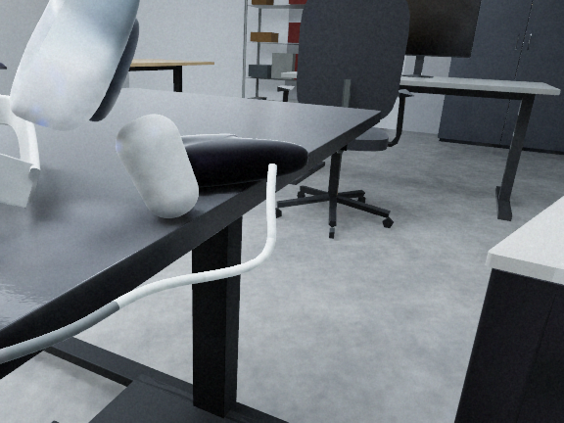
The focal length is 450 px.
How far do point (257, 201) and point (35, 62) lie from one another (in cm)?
18.8

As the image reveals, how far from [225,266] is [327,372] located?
0.61 meters

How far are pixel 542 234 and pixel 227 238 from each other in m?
0.56

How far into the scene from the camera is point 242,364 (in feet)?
4.22

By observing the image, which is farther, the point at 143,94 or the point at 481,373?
the point at 143,94

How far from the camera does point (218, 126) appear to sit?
55.9 centimetres

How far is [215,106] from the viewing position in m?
0.75

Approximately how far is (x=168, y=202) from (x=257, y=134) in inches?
11.72

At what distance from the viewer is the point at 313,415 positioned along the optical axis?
112.9 cm

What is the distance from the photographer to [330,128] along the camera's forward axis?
1.933ft

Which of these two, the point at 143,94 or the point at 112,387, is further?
the point at 112,387

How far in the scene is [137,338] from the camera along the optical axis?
1365 mm

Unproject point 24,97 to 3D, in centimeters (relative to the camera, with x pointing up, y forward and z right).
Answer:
(4.8, 18.0, -10.8)

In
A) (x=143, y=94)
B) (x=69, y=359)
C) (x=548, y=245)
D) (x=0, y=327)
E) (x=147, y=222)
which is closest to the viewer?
(x=0, y=327)

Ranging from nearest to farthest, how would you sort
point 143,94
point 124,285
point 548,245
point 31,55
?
point 31,55, point 124,285, point 548,245, point 143,94

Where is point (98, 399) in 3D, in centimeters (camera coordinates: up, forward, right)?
(-48.4, 111.7, -47.3)

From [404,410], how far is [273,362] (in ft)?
1.23

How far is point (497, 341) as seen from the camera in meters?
0.32

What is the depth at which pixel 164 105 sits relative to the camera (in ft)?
2.41

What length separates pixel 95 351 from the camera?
1.14 meters

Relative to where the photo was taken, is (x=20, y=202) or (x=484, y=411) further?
(x=484, y=411)

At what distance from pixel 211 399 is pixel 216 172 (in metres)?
0.81

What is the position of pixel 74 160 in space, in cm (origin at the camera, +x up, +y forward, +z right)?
(4.3, 36.6, -17.5)
